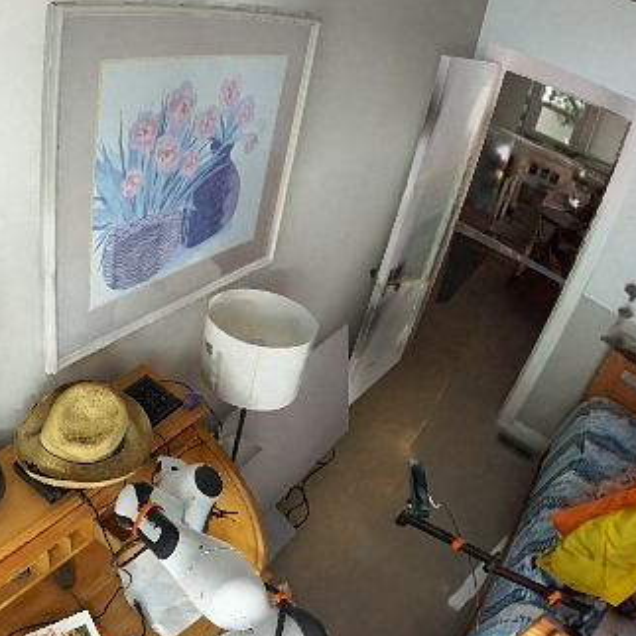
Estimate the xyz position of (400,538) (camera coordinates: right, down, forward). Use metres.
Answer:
(0.423, 1.046, 2.684)

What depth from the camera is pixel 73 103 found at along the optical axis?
3.199 ft

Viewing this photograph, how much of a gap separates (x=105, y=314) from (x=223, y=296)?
474 mm

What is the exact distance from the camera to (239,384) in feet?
5.24

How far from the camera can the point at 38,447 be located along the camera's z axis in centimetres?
112.4

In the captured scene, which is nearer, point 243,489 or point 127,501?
point 127,501

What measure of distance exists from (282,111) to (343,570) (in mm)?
1911

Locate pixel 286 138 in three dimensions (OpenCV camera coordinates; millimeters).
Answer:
(-82, -532, 1695)

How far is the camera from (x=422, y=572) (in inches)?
100.17

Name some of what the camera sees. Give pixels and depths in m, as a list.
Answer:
- hat (97, 420): 1.162 m
- white floor lamp (258, 377): 1.581 m

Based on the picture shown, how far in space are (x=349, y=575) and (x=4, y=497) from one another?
177.1cm

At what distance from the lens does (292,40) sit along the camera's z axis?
1488 mm

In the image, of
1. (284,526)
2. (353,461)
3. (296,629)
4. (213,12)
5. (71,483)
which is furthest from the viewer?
(353,461)

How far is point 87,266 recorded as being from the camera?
120.7cm

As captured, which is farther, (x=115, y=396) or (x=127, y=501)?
(x=115, y=396)

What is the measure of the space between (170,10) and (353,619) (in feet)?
7.46

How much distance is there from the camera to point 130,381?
1451mm

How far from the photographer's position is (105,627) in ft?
4.16
